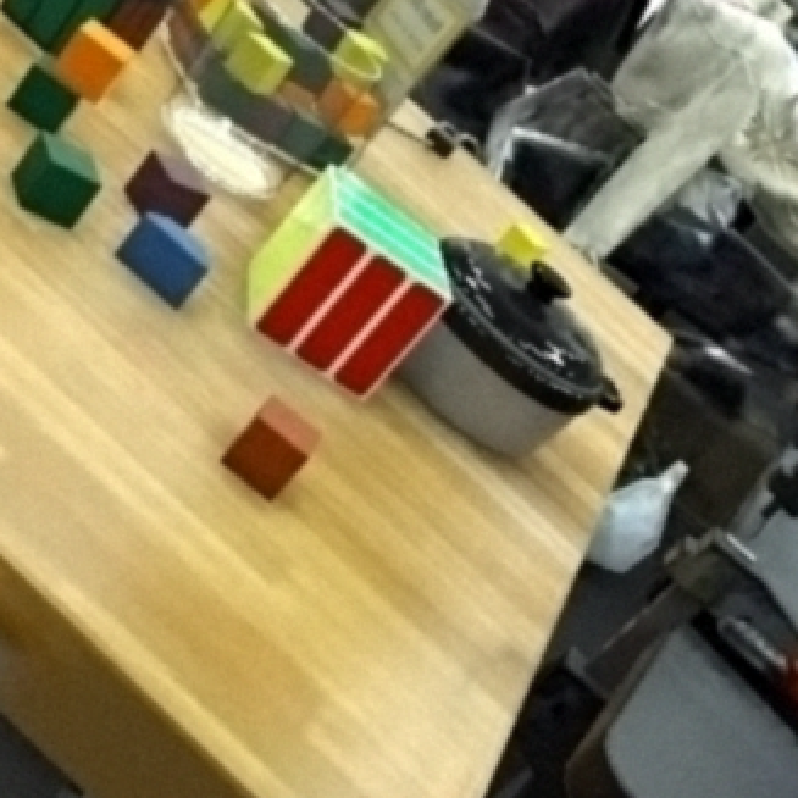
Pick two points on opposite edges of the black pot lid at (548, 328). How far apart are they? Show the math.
Actual size ≈ 11.0 cm
Edges: (456, 236), (602, 382)
Size in the image = √((602 - 456)² + (382 - 236)²) = 206 px
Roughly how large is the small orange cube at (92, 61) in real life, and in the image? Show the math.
Actual size ≈ 2.7 cm
Edges: (68, 43), (116, 79)
Size in the image = √((116 - 68)² + (79 - 43)²) = 60 px
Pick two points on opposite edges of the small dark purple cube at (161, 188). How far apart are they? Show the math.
Actual size ≈ 3.5 cm
Edges: (137, 170), (197, 216)
Size in the image = √((197 - 137)² + (216 - 170)²) = 76 px
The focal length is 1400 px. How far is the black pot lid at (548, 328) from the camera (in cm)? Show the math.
Distance from the camera = focal length · actual size / size in the image = 1400 · 11.0 / 206 = 74.8 cm
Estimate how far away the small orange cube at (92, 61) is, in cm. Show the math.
Distance from the camera = focal length · actual size / size in the image = 1400 · 2.7 / 60 = 63.0 cm
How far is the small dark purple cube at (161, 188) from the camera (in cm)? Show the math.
Distance from the camera = focal length · actual size / size in the image = 1400 · 3.5 / 76 = 64.5 cm
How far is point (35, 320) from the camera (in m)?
0.53
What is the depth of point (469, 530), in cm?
64.9
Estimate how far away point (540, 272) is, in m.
0.73
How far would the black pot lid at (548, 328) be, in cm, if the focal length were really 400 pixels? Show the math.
Distance from the camera = focal length · actual size / size in the image = 400 · 11.0 / 206 = 21.4 cm
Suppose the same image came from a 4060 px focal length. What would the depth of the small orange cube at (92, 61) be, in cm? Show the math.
Distance from the camera = focal length · actual size / size in the image = 4060 · 2.7 / 60 = 182.7 cm
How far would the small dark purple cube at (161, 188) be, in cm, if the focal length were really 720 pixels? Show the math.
Distance from the camera = focal length · actual size / size in the image = 720 · 3.5 / 76 = 33.2 cm
